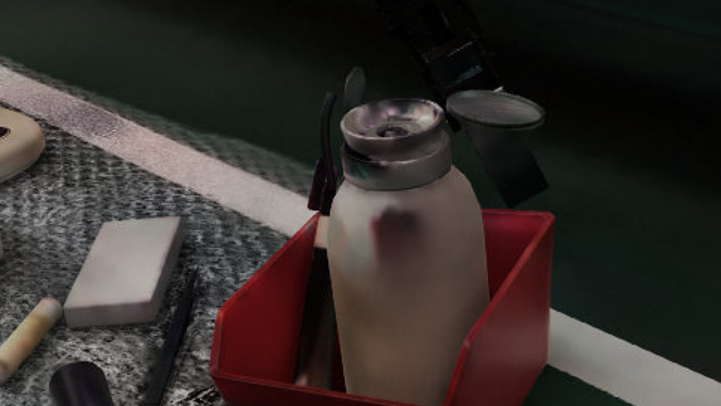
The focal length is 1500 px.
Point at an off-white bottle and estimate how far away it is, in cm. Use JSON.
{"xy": [406, 155], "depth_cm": 55.8}
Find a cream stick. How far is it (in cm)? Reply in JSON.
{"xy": [45, 312], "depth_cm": 72.1}
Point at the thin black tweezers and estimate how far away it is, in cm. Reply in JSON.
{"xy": [163, 363], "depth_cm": 68.0}
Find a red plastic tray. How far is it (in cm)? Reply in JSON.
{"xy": [261, 321], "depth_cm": 62.8}
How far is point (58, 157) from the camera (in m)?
0.93
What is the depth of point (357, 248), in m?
0.57
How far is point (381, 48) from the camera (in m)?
1.07
